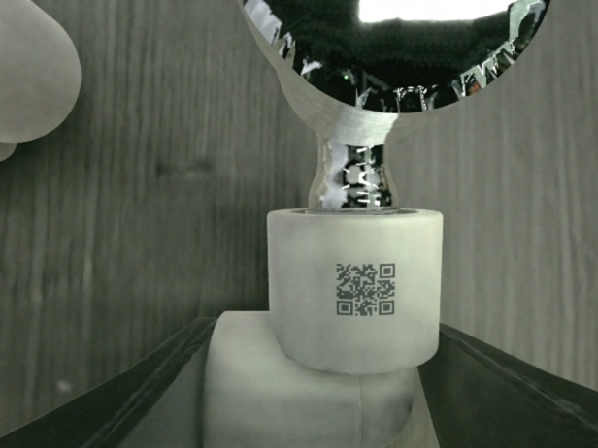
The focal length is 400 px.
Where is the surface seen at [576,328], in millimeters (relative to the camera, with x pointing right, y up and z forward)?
(94, -35, 137)

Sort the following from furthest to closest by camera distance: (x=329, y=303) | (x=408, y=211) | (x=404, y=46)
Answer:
(x=408, y=211) → (x=329, y=303) → (x=404, y=46)

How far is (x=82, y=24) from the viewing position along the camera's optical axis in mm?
124

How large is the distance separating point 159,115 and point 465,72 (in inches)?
4.22

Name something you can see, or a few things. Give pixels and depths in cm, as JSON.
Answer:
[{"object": "white pipe elbow", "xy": [334, 347], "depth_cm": 7.3}]

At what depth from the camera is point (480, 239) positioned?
0.443 ft

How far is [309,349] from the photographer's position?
0.076 metres

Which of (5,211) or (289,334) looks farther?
(5,211)

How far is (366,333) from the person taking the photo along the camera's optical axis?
0.072 m

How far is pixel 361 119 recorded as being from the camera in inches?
1.75

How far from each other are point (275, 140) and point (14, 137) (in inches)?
2.71

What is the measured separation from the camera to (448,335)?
0.089 metres

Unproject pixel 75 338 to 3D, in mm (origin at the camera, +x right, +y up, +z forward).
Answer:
(-65, -34, 118)

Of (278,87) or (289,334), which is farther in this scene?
(278,87)

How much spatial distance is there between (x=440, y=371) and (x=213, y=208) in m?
0.078

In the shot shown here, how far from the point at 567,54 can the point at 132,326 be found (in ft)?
0.569

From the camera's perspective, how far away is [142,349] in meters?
0.120

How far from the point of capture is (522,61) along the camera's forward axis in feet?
0.465
